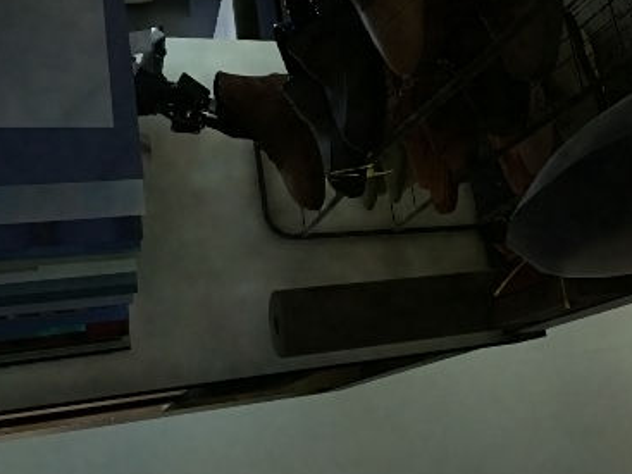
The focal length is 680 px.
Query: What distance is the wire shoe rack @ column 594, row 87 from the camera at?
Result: The depth is 2.8 feet.
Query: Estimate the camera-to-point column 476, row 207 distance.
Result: Around 5.0 feet.
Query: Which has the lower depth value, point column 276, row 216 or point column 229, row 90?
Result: That would be point column 229, row 90.
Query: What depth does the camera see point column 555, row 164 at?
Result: Close to 2.0 feet.
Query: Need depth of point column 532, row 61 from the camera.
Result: The depth is 2.9 feet.
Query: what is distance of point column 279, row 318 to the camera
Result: I'd say 4.0 feet.
